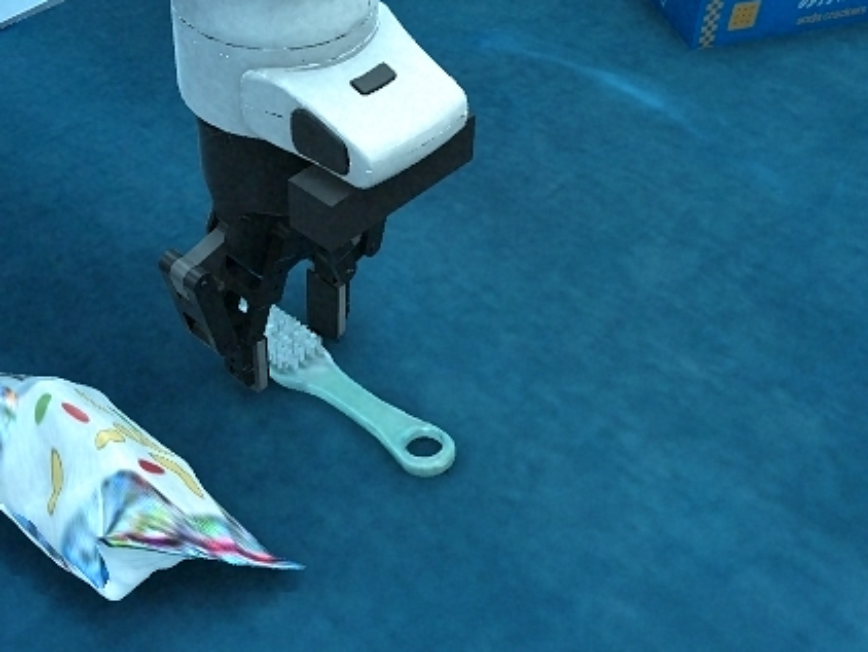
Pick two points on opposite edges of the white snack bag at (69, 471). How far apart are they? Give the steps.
Actual span ~ 6.7 cm
Edges: (20, 528), (121, 413)
Apparent span = sqrt((121 - 20)**2 + (528 - 413)**2) = 153 px
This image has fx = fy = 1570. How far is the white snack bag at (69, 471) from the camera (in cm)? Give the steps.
Depth = focal length * actual span / apparent span = 1570 * 6.7 / 153 = 68.8 cm
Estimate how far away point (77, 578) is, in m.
0.720
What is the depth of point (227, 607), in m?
0.714
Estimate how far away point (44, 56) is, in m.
1.002
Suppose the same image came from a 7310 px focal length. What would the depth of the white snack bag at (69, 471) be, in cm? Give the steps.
Depth = focal length * actual span / apparent span = 7310 * 6.7 / 153 = 320.1 cm
